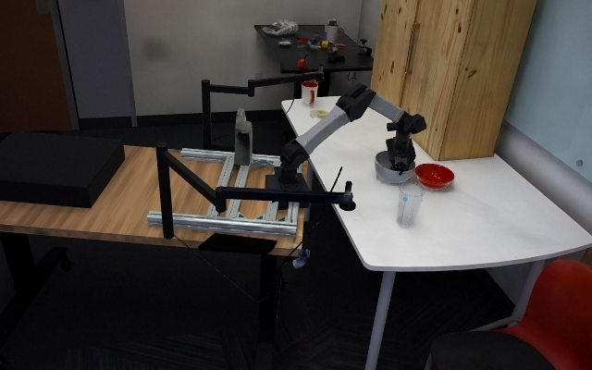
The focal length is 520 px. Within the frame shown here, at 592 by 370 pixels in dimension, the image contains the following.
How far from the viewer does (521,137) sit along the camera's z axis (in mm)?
2359

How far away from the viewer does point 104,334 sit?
2309 mm

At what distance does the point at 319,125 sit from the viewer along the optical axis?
1.845 meters

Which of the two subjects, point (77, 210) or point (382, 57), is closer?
point (77, 210)

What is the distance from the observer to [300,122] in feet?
8.634

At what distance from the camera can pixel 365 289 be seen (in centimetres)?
266.2

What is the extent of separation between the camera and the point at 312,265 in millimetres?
2792

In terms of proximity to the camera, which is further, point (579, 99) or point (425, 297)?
point (425, 297)

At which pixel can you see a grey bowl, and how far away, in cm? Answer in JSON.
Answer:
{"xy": [403, 178], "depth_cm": 212.8}

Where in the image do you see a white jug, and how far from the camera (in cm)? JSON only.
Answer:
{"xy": [334, 30], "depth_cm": 352.9}

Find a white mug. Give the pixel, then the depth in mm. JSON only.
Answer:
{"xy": [308, 90], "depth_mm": 2757}

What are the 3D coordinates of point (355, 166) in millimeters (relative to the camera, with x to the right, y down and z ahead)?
(262, -83, 2277)

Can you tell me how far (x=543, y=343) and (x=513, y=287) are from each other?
0.660 metres

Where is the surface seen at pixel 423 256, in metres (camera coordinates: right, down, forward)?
(0.432, 0.243, 1.761)

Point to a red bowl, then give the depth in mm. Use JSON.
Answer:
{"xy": [430, 180], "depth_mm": 2198}

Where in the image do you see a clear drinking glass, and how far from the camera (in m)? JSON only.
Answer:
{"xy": [413, 203], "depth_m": 1.830}

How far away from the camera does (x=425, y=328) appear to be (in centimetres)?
245.1

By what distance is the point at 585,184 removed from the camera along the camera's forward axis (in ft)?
6.633

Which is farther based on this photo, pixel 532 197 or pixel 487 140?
pixel 487 140

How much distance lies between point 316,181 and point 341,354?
1476 millimetres

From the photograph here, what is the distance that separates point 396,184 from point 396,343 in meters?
0.753

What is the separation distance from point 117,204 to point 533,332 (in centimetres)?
156.8
